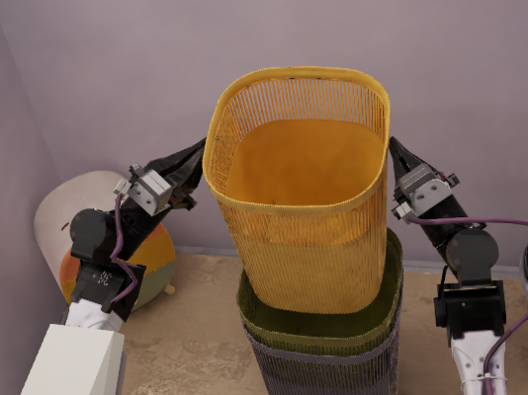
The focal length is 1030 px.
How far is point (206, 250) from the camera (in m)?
2.174
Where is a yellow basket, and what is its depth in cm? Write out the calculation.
Pixel: (324, 258)
Endpoints: (290, 311), (299, 66)
Apparent span = √((299 − 290)² + (311 − 66)²) = 245 px
Physical span ≈ 36.5 cm
Distance = focal length × physical span ÷ apparent span = 1030 × 36.5 ÷ 245 = 153.4 cm
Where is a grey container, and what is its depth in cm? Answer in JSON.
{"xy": [388, 348], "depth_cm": 157.9}
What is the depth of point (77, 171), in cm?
210.5
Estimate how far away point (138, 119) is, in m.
1.969
